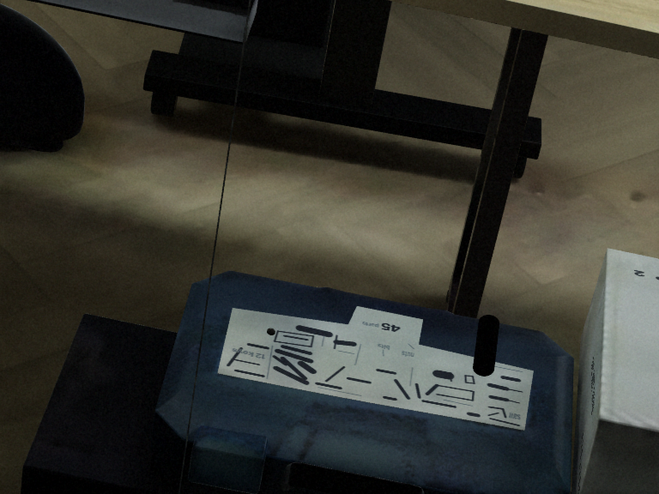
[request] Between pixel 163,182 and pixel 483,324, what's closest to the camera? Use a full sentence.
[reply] Of pixel 163,182 and pixel 483,324, the camera is closer to pixel 483,324.
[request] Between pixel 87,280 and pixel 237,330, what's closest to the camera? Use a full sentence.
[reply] Of pixel 87,280 and pixel 237,330, the camera is closer to pixel 237,330.
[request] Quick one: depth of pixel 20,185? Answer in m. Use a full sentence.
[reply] From where the picture was taken, pixel 20,185 is about 2.81 m away.
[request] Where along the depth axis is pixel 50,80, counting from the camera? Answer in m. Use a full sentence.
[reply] In this image, the depth of pixel 50,80 is roughly 2.81 m.
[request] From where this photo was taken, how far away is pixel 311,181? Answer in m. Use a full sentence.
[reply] In camera coordinates, pixel 311,181 has a depth of 2.93 m.
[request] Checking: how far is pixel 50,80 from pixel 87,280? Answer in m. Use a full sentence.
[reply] A straight line from pixel 50,80 to pixel 87,280 would be 0.33 m long.
